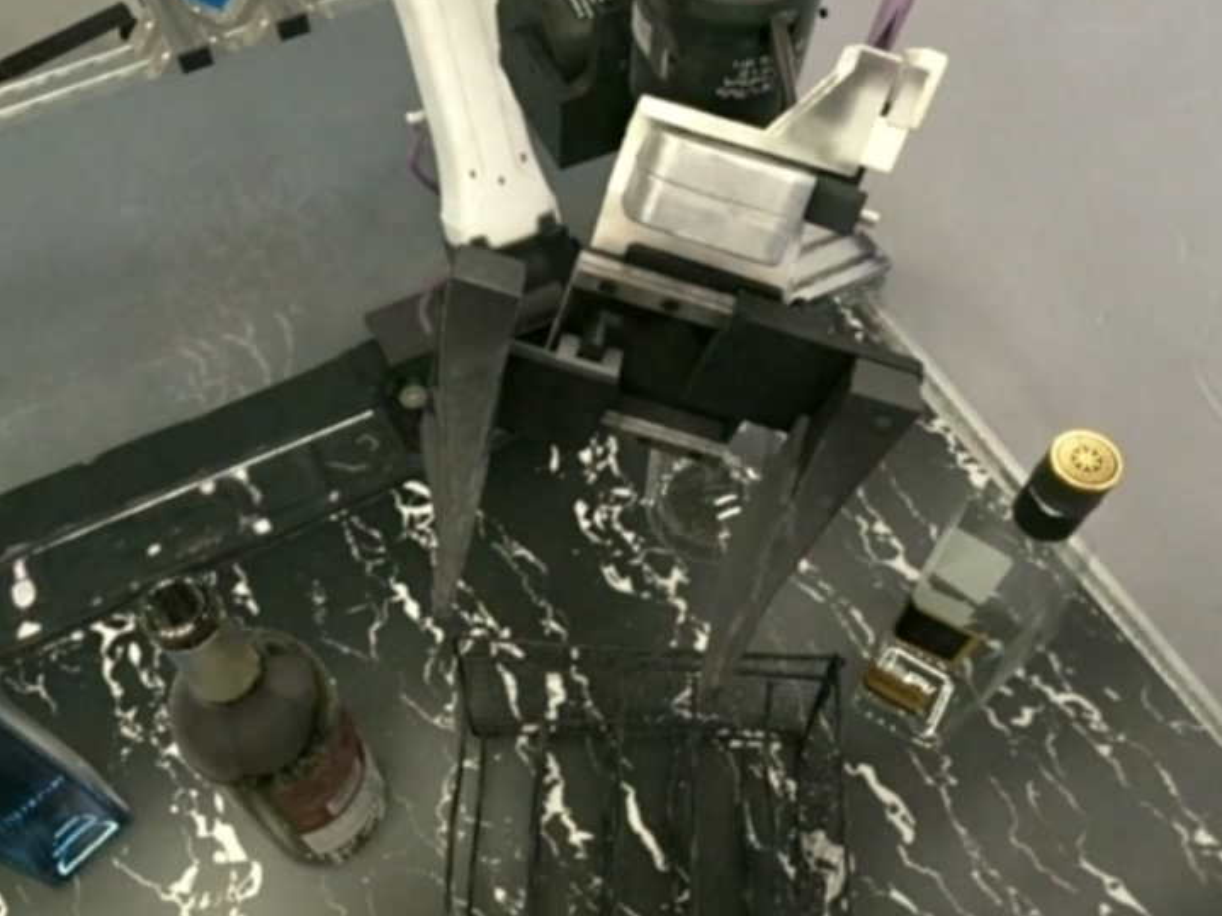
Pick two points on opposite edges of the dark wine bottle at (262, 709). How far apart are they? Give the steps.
Physical span ≈ 7.2 cm
Opposite edges: (198, 774), (315, 657)
Apparent span = √((315 - 198)² + (774 - 657)²) = 165 px
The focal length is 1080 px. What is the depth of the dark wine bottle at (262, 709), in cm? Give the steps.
Depth = focal length × physical span / apparent span = 1080 × 7.2 / 165 = 47.1 cm
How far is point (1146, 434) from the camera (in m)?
0.694
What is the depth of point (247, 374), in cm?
82.4
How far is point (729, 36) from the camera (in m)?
0.315
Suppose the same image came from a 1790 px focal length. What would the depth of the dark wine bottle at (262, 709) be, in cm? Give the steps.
Depth = focal length × physical span / apparent span = 1790 × 7.2 / 165 = 78.1 cm
